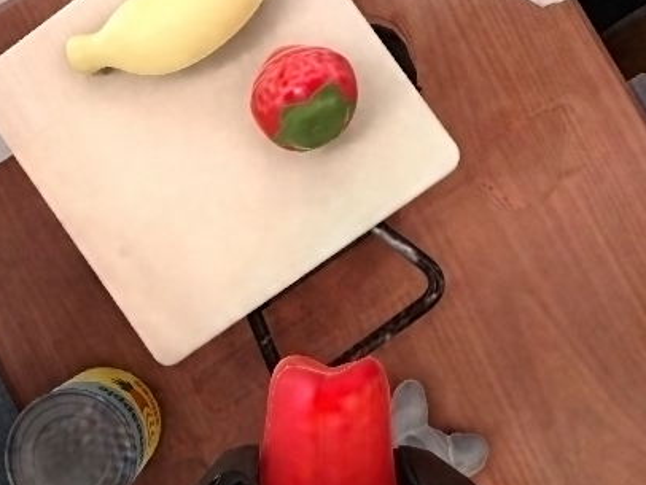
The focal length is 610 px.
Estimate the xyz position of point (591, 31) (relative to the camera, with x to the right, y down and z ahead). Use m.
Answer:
(0.153, -0.122, 0.353)

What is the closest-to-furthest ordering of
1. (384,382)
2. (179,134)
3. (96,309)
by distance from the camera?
(384,382)
(179,134)
(96,309)

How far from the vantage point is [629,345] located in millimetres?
354

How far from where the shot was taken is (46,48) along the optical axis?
0.796 feet

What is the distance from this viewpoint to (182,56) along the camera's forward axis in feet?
0.729

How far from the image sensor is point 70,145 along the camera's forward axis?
9.57 inches

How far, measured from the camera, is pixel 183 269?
9.64 inches

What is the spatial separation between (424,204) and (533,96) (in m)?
0.088

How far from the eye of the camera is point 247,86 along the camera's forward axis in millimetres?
245

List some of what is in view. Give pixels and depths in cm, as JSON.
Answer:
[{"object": "red strawberry", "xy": [296, 104], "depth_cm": 20.9}, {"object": "short can", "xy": [110, 411], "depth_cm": 29.5}]

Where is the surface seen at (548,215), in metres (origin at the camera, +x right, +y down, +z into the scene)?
(0.127, -0.016, 0.352)

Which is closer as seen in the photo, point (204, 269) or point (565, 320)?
point (204, 269)

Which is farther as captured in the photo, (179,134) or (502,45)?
(502,45)

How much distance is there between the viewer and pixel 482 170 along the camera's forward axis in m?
0.351

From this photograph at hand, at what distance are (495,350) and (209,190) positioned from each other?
0.643ft

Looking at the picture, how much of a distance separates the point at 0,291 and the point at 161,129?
173 millimetres

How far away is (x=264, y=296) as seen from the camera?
0.246 meters

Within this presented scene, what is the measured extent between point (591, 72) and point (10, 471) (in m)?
0.372
